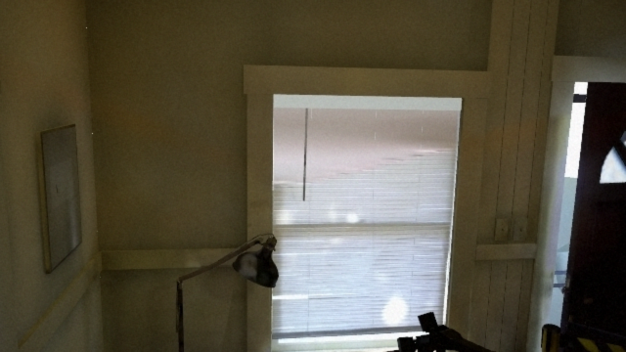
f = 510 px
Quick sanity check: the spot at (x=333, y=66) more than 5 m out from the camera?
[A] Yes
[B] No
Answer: B
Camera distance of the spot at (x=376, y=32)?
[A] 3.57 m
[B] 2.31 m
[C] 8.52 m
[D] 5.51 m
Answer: B
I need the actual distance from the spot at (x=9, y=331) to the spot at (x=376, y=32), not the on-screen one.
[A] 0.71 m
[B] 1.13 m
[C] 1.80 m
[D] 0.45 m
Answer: C
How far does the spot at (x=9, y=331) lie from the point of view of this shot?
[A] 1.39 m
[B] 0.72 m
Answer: A
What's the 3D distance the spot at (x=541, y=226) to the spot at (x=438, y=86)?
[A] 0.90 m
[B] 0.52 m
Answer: A
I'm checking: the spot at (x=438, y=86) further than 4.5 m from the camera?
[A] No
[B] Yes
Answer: A
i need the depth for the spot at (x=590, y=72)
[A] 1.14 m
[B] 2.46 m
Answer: B
